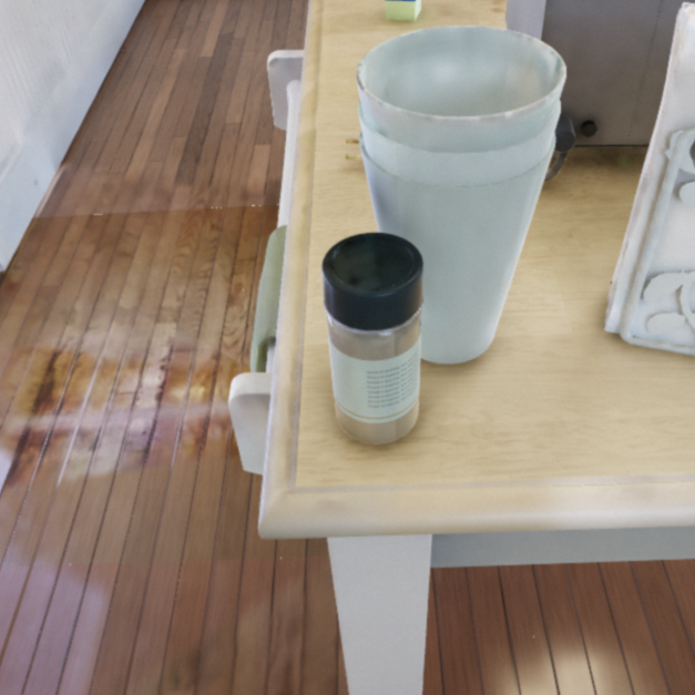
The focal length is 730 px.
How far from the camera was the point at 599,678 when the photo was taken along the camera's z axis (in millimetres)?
1148

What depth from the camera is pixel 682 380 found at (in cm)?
39.1

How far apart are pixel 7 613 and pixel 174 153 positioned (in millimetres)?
1557

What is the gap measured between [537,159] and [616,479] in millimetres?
158

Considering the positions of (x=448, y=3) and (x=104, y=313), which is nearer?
(x=448, y=3)

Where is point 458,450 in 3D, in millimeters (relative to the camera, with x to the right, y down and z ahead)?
(56, 52, 368)

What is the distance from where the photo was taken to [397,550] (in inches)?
16.28

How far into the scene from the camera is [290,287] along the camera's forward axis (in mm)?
470

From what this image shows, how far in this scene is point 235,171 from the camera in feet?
7.488

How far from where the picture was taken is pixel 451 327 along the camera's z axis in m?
0.381

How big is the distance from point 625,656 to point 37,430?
124.3cm

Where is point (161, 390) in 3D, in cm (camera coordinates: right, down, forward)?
(-42.2, 9.8, 164.5)

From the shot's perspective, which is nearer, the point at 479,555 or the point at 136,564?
the point at 479,555

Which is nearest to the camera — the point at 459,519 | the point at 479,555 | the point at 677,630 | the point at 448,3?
the point at 459,519

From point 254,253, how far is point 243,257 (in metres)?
0.034

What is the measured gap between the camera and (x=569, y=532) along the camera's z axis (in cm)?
41.5

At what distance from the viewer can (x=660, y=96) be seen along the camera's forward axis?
1.606 feet

